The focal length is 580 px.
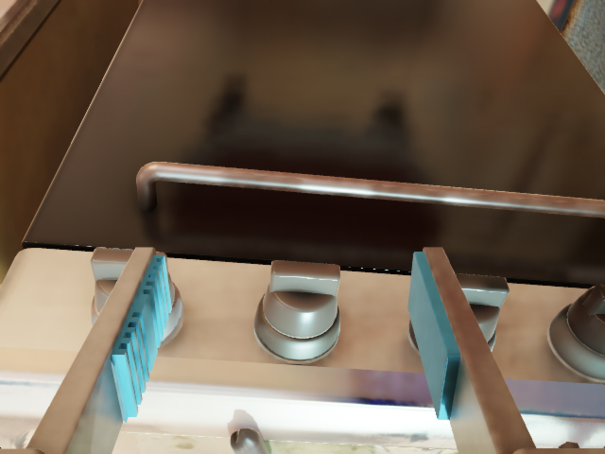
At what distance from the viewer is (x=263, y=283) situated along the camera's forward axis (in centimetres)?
37.5

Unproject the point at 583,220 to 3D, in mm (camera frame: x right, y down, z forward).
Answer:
(226, -5, 463)

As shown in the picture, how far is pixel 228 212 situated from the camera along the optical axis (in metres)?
0.424

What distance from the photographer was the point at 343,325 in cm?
35.7

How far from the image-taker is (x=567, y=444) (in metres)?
0.101

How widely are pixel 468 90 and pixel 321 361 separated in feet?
1.239

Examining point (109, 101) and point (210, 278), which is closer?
point (210, 278)

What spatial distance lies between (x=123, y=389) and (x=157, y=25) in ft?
1.853

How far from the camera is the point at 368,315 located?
36.5 cm

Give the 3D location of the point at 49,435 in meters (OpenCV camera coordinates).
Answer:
(-0.049, 0.040, 0.111)

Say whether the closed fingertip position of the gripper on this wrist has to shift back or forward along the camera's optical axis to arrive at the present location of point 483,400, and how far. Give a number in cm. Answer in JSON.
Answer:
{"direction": "back", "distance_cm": 5.9}

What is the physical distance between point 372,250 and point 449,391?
0.906 ft

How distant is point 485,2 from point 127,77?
1.652ft

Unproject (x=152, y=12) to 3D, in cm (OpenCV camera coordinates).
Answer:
(-16.8, -24.0, 64.7)

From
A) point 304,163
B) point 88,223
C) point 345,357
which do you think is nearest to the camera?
point 345,357

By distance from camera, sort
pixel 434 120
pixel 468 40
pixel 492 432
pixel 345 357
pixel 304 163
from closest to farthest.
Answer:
1. pixel 492 432
2. pixel 345 357
3. pixel 304 163
4. pixel 434 120
5. pixel 468 40

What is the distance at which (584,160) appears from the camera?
0.527 m

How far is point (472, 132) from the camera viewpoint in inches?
21.23

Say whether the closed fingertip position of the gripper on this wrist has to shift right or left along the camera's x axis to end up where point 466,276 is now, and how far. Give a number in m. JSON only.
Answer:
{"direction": "right", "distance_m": 0.096}

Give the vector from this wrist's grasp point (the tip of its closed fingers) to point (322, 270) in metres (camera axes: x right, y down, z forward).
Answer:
(0.015, 0.007, 0.137)

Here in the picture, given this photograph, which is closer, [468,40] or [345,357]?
[345,357]

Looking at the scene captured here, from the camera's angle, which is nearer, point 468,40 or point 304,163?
point 304,163

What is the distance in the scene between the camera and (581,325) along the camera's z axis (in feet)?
1.117

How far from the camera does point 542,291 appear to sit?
397mm

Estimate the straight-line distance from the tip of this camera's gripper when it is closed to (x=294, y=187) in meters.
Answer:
0.226

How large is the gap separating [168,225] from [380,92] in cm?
27.5

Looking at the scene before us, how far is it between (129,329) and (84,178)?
0.323 metres
